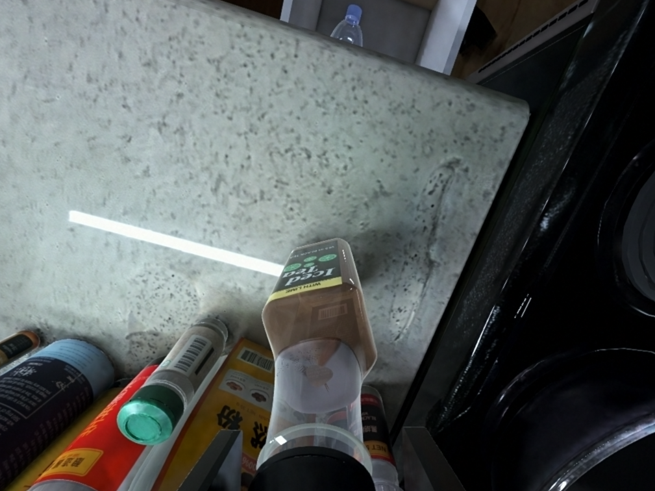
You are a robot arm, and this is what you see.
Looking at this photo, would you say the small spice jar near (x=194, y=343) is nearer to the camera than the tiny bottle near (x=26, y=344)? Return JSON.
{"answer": true}
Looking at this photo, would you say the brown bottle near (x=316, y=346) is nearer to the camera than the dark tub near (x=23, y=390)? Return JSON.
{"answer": true}
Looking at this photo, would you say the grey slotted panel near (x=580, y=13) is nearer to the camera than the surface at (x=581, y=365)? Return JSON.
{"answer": true}
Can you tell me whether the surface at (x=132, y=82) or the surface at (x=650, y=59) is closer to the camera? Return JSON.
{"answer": "surface at (x=650, y=59)"}
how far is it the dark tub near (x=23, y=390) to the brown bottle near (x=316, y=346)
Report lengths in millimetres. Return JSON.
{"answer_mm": 305}
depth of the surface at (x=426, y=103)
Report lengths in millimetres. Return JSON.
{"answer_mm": 235}
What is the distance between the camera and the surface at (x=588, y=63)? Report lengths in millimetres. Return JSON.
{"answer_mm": 195}
